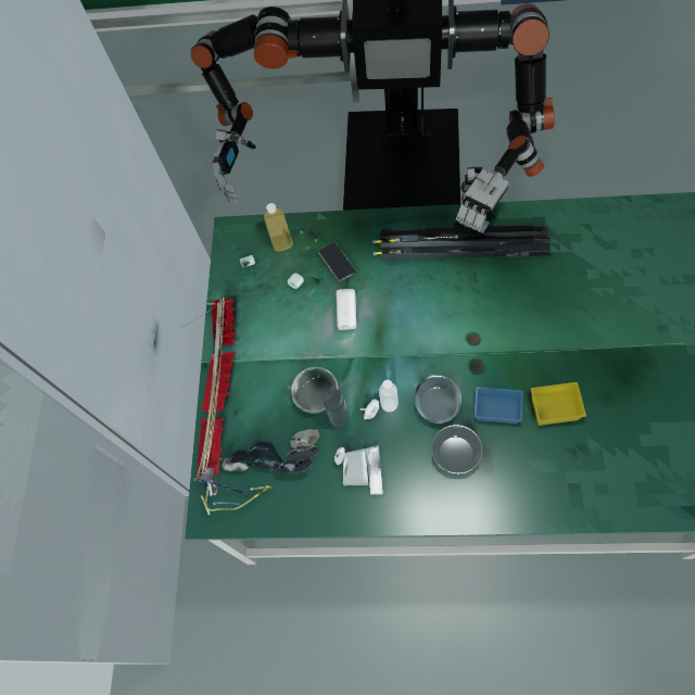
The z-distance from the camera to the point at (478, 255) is 2.53 m.
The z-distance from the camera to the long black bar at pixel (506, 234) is 2.57 m.
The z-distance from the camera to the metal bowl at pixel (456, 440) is 2.27 m.
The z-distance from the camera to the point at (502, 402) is 2.31 m.
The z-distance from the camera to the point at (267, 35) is 2.49 m.
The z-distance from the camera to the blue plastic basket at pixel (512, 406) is 2.30 m.
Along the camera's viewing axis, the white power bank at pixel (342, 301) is 2.49 m out.
